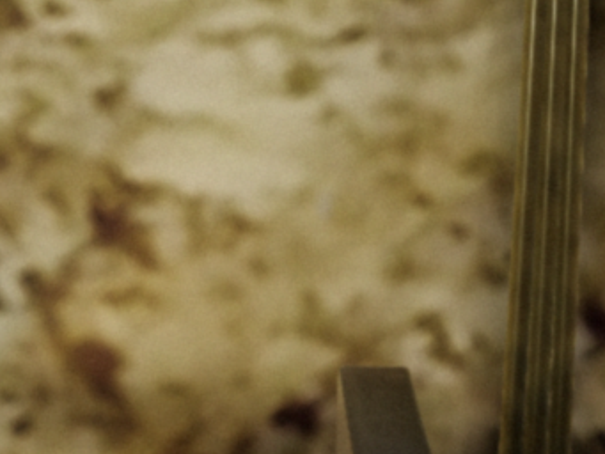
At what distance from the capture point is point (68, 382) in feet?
0.66

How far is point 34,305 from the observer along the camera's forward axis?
0.20 m

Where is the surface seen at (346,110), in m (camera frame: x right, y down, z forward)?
(0.006, -0.015, 0.201)

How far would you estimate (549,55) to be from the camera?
0.19 m

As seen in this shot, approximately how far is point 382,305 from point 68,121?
47mm

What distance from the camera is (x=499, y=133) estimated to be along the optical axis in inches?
7.93

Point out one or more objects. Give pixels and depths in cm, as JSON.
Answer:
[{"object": "metal wire skimmer spoon", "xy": [556, 77], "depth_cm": 18.8}]

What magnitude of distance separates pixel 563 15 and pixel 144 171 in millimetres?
56

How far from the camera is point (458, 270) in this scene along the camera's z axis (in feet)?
0.66

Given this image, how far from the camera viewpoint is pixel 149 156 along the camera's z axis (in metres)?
0.20

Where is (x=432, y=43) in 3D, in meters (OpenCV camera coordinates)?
(0.017, -0.024, 0.201)

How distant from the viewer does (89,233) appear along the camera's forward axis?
0.20m

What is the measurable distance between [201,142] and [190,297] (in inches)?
0.79

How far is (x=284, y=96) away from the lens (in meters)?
0.20

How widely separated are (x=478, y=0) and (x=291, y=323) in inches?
1.89
